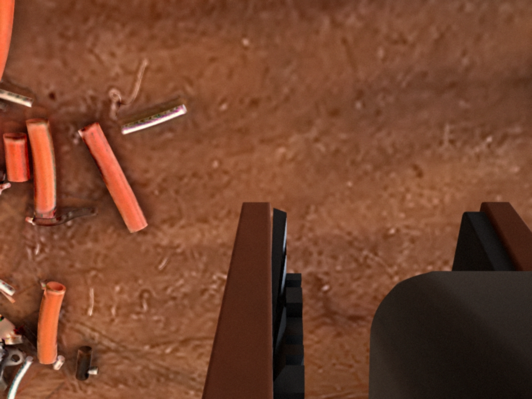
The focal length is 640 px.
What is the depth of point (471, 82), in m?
0.222
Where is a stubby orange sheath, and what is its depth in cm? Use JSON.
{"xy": [18, 156], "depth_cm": 23.8}
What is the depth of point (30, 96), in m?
0.238
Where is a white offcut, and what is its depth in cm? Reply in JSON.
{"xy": [138, 124], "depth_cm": 23.4}
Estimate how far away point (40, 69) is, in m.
0.234
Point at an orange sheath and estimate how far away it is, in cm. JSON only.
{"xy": [47, 330], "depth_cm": 26.3}
